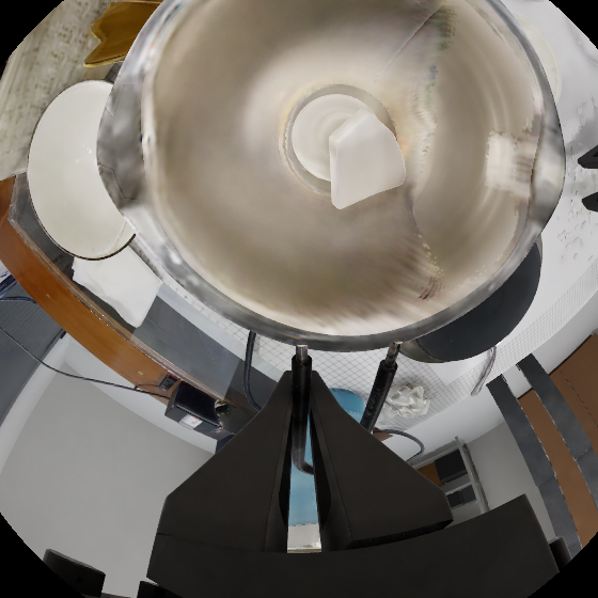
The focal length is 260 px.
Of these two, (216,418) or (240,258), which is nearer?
(240,258)

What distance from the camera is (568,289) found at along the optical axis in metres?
0.21

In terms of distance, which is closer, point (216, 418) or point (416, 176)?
point (416, 176)

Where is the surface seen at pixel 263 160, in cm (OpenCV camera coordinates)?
(-1.5, -5.6, 9.4)

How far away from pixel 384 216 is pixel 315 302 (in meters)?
0.05

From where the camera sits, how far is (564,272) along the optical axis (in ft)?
0.65

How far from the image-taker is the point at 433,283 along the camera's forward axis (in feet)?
0.27

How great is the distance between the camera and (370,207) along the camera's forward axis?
0.11 metres

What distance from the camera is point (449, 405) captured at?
32.1 centimetres

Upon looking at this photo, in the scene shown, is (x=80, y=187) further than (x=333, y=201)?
Yes

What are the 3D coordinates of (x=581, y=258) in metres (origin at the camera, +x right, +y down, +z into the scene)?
(0.356, -0.046, 0.186)

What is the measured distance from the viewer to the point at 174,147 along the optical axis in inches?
2.41

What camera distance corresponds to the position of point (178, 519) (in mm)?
29

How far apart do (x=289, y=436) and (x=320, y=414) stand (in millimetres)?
30

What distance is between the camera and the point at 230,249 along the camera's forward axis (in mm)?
80

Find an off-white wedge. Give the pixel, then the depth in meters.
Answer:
(360,173), 0.082 meters

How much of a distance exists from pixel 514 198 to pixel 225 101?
102mm

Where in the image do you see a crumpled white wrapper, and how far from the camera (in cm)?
(404, 397), 26.5 cm

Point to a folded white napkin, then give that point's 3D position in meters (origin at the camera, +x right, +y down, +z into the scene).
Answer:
(130, 289), at (-0.153, -0.007, 0.203)

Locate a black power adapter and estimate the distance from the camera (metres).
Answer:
(202, 406), 0.272 metres

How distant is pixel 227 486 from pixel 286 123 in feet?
0.40
